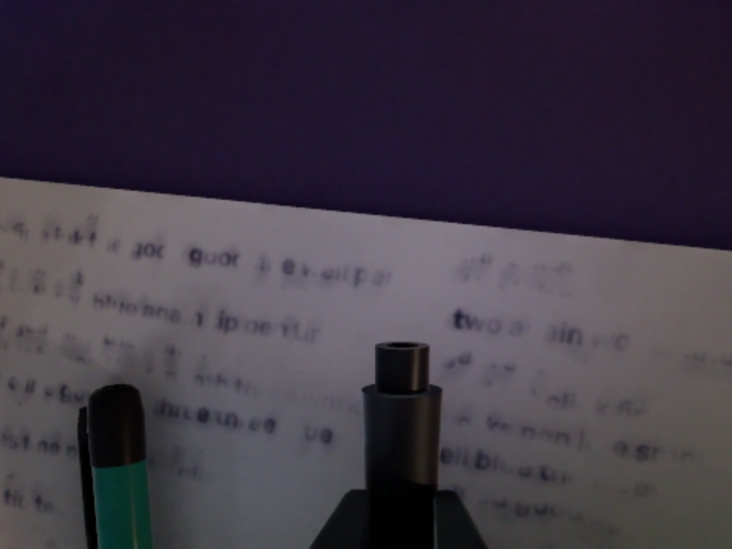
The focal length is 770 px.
Tell me the distance from the camera to the green pen barrel at (124, 513).
=> The camera is 16.8cm from the green pen barrel at (124, 513).
how far away is pixel (101, 279) from the camera in this shot
=> I'd estimate 18.1cm.
Pick the nearer of pixel (654, 299) and pixel (162, 481).
=> It's pixel (654, 299).
Work out which of pixel (22, 407) and pixel (531, 540) is closer to the camera.
=> Pixel (531, 540) is closest.
What's the depth to pixel (349, 340)?
=> Its depth is about 16.5cm.
How far away does pixel (400, 328) sit from the point where this was shot?
=> Depth: 16.2cm.
How long would a straight line from the green pen barrel at (124, 513) to pixel (531, 540) be?
=> roughly 8.6cm
